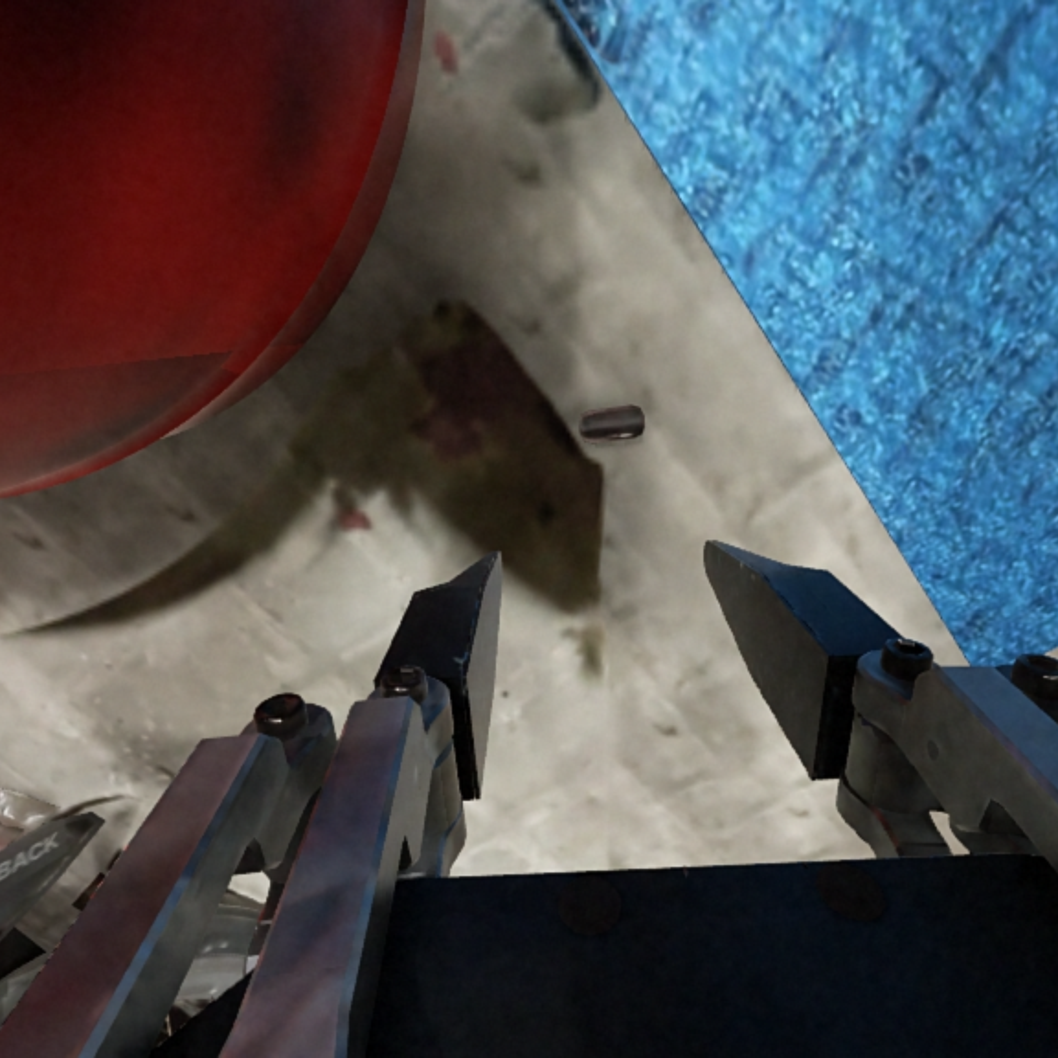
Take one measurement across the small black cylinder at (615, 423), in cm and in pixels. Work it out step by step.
True size ≈ 4.1 cm
Edges: (578, 428), (644, 420)
Size in pixels = √((644 − 578)² + (428 − 420)²) = 66 px
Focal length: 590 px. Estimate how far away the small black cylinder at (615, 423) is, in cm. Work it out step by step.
Distance from the camera = focal length × true size / size in pixels = 590 × 4.1 / 66 = 36.7 cm
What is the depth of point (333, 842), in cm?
4.2
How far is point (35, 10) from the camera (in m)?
0.105
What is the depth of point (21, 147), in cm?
11.6
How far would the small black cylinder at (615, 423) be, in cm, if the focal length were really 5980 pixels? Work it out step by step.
Distance from the camera = focal length × true size / size in pixels = 5980 × 4.1 / 66 = 371.5 cm
